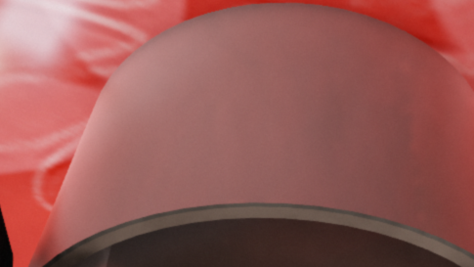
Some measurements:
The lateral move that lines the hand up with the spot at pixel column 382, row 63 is 1.7 centimeters to the right.
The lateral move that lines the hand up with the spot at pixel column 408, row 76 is 2.2 centimeters to the right.
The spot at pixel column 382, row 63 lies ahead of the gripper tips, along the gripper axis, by 0.7 centimeters.
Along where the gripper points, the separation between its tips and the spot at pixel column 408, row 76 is 0.7 centimeters.
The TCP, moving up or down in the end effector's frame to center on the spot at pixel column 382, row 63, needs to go 2.7 centimeters up.
